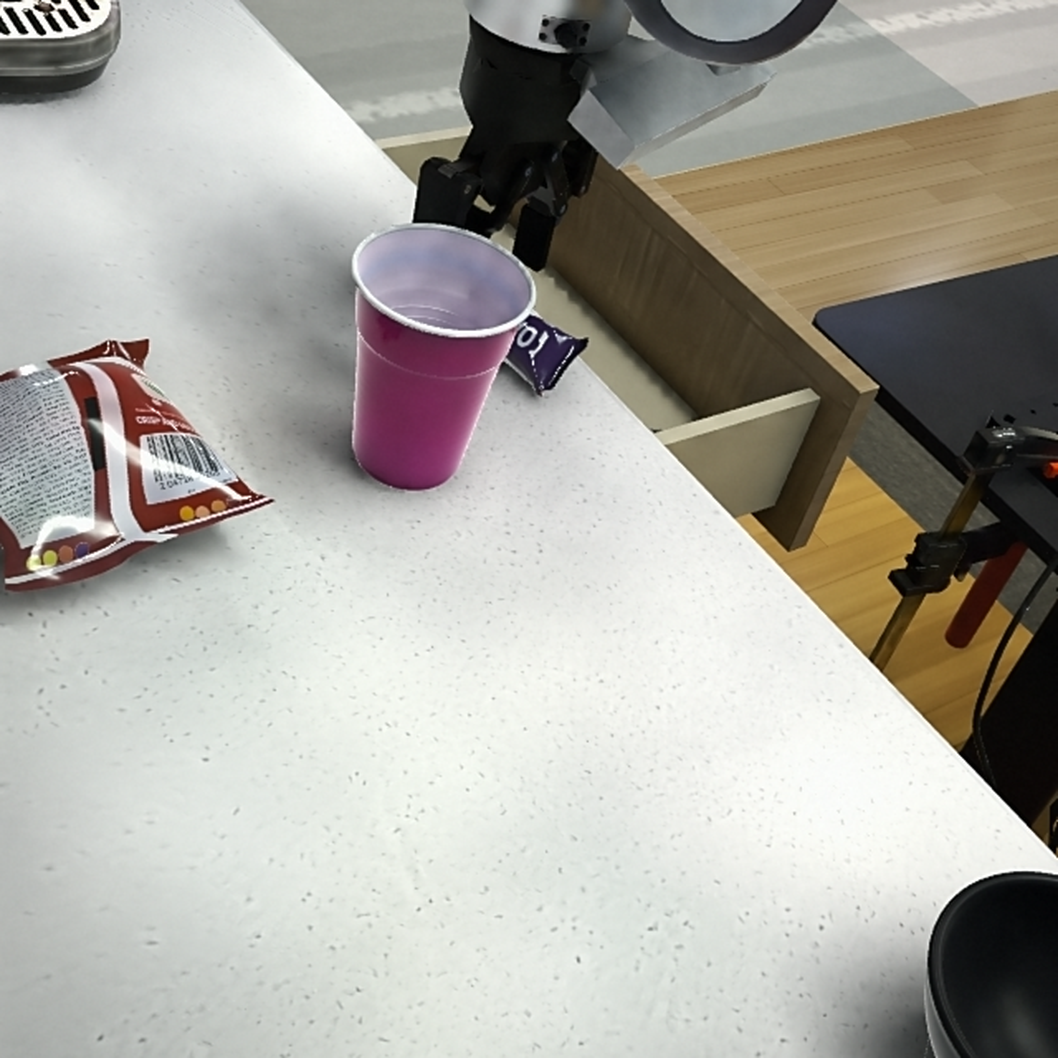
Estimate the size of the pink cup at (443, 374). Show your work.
Actual size ≈ 13.3 cm
Edges: (442, 224), (444, 482)
Apparent size = √((444 − 442)² + (482 − 224)²) = 258 px
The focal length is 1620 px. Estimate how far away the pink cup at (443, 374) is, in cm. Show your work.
Distance from the camera = focal length × actual size ÷ apparent size = 1620 × 13.3 ÷ 258 = 83.5 cm
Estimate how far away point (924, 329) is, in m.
1.22
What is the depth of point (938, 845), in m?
0.76
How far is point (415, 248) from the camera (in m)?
0.83
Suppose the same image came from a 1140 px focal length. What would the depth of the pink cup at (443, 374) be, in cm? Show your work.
Distance from the camera = focal length × actual size ÷ apparent size = 1140 × 13.3 ÷ 258 = 58.8 cm
